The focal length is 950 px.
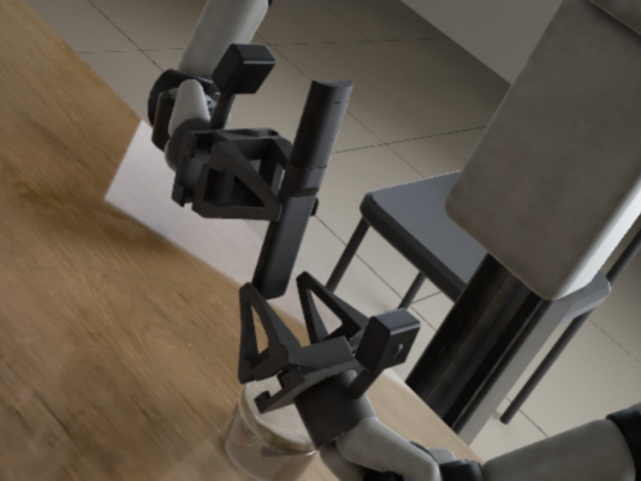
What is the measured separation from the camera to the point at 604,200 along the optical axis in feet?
2.999

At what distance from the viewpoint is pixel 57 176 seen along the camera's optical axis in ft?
3.528

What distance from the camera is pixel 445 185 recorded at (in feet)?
6.832

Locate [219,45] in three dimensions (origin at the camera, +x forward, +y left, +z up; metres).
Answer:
(0.973, 0.104, 0.200)

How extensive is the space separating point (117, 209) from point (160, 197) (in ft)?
0.223

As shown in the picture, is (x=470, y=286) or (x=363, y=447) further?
(x=470, y=286)

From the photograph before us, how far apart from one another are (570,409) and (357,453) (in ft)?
6.066

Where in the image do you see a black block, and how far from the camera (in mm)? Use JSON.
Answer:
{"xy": [273, 275], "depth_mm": 805}

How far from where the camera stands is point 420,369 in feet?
4.076

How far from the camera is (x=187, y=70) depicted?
969 mm

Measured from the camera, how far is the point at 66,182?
1.074 metres

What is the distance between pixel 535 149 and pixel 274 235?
12.48 inches

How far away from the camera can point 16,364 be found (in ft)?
2.739

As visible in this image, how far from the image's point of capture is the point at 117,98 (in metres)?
1.265

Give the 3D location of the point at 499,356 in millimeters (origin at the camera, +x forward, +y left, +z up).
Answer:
(1159, -218, -142)

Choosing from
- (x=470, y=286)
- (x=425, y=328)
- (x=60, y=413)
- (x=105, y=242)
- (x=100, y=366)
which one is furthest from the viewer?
(x=425, y=328)

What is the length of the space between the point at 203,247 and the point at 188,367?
0.655ft

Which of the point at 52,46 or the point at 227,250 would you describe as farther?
the point at 52,46
